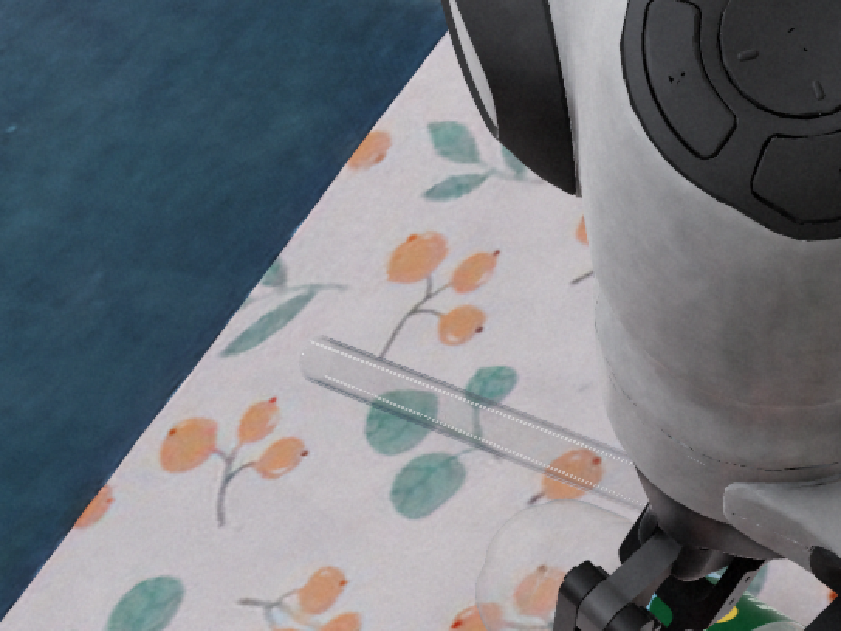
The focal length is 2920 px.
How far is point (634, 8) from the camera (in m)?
0.57
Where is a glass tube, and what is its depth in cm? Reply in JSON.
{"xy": [454, 405], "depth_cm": 112.9}
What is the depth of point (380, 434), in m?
1.17
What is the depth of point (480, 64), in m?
0.63
